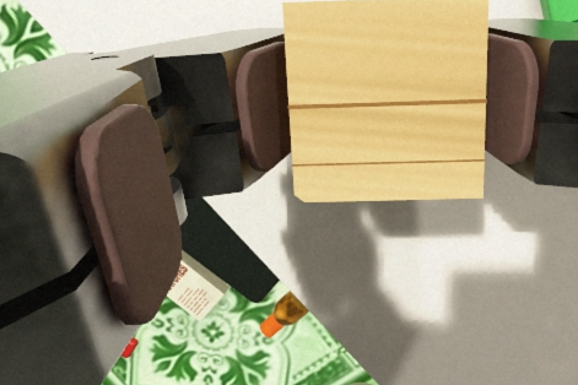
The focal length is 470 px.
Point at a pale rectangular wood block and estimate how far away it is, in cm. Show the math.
Location: (349, 121)
Edge pixels: (288, 101), (485, 96)
Span in pixels = √((485 − 288)² + (101 − 96)²) = 197 px
Actual span ≈ 4.7 cm
Depth = focal length × actual span ÷ span in pixels = 470 × 4.7 ÷ 197 = 11.2 cm
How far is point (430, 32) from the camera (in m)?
0.108
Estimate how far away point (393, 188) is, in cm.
11.7
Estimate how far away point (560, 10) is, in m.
0.185
